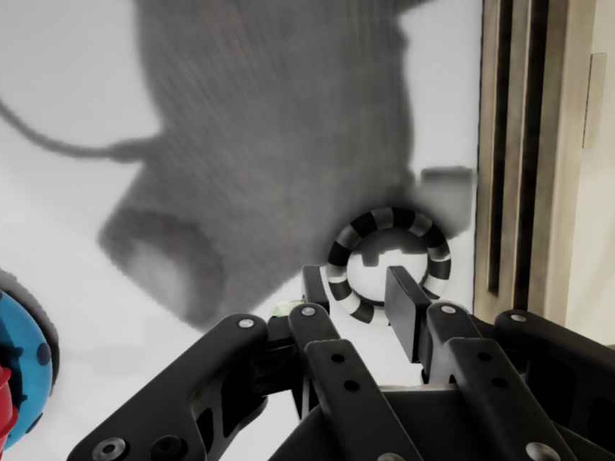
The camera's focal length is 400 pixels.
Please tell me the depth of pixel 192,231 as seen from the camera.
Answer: 0.190 m
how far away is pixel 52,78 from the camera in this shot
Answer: 0.166 m
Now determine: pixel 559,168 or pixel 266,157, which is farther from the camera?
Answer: pixel 266,157
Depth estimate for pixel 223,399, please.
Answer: 0.118 m
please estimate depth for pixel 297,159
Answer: 0.185 m
